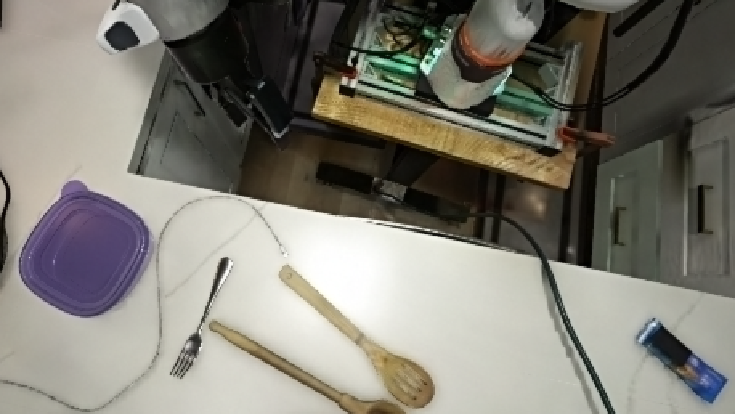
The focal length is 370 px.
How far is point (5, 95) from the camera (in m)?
0.659
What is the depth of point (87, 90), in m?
0.661
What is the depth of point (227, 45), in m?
0.360
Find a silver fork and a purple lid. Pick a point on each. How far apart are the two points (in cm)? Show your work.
Silver fork: at (190, 347), depth ~ 57.2 cm
Purple lid: at (89, 225), depth ~ 56.2 cm
Gap across the image ~ 24.2 cm
Depth gap = 57.2 - 56.2 = 1.0 cm
Total distance = sqrt(gap across the image**2 + depth gap**2) = sqrt(24.2**2 + 1.0**2) = 24.2 cm
